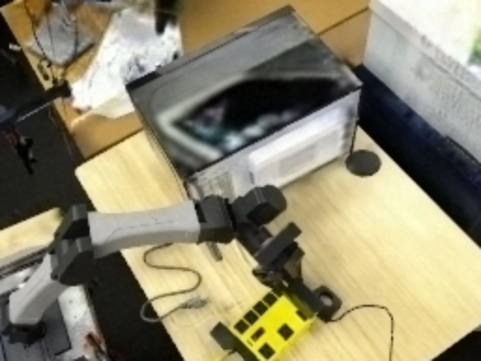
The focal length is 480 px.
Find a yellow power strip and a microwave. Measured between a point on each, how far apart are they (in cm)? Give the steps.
Yellow power strip: pixel (277, 328), depth ≈ 100.9 cm
Microwave: pixel (259, 128), depth ≈ 97.8 cm
Offset in the image plane ≈ 41.4 cm
Depth offset = 100.9 - 97.8 = 3.1 cm
Straight-line distance = sqrt(offset in the image plane^2 + depth offset^2) = sqrt(41.4^2 + 3.1^2) = 41.5 cm
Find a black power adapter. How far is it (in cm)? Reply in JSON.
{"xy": [311, 309], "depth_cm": 91.4}
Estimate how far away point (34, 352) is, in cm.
107.1
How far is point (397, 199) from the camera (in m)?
1.16
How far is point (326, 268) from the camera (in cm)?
110.1
